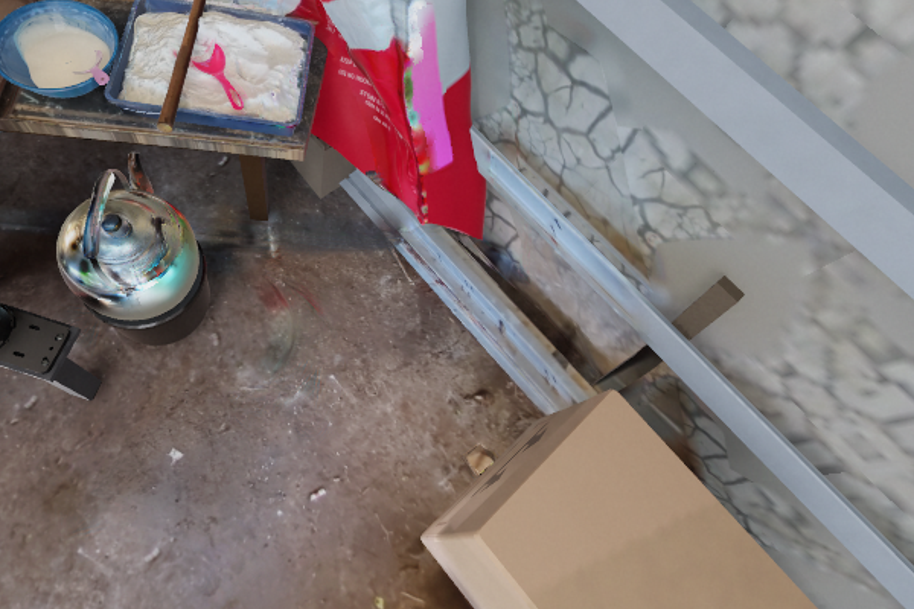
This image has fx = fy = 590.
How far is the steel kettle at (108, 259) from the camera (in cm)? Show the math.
Real size ≈ 21.3 cm
Opposite edges: (70, 288), (178, 210)
Size in pixels = sqrt((178 - 70)^2 + (288 - 210)^2) = 133 px
Distance = focal length * real size / size in pixels = 590 * 21.3 / 133 = 94.5 cm
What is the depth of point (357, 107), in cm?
115.2
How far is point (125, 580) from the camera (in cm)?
106.3
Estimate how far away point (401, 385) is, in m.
1.272
